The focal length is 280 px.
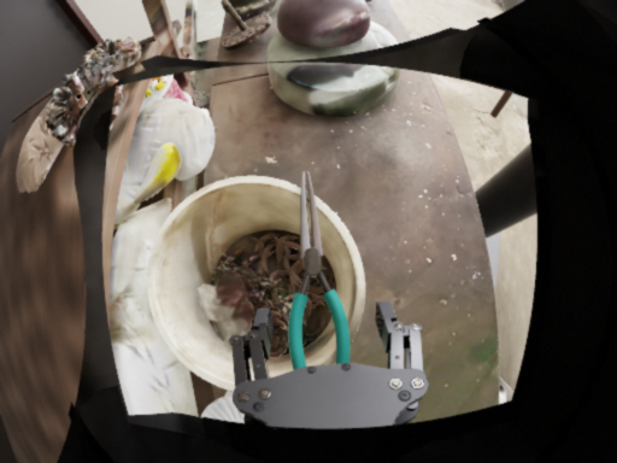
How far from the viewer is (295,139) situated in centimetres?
48.2

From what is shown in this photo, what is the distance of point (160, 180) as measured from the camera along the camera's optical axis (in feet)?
1.152

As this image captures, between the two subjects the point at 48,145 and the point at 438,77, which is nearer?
the point at 48,145

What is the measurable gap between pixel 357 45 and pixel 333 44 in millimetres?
54

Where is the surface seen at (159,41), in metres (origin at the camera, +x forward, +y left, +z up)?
(0.336, 0.248, 0.317)

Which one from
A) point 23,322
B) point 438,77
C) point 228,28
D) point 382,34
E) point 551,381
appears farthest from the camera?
point 438,77

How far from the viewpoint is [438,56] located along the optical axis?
0.013 meters

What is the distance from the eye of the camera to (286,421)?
95mm

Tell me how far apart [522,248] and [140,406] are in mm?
1671

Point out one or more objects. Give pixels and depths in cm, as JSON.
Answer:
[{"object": "needle nose pliers", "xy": [310, 255], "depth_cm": 22.5}, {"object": "brown slotted disc", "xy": [264, 21], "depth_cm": 51.5}]

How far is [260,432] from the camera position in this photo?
0.018 m

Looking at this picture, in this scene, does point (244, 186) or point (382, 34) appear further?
point (382, 34)

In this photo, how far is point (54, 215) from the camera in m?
0.282

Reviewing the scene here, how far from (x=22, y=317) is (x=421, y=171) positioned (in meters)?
0.732

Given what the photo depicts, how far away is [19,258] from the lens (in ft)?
0.905

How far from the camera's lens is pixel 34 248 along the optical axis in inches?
10.85

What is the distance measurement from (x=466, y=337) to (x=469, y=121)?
1518 mm

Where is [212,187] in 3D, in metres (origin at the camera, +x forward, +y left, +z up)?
(0.256, 0.094, 0.043)
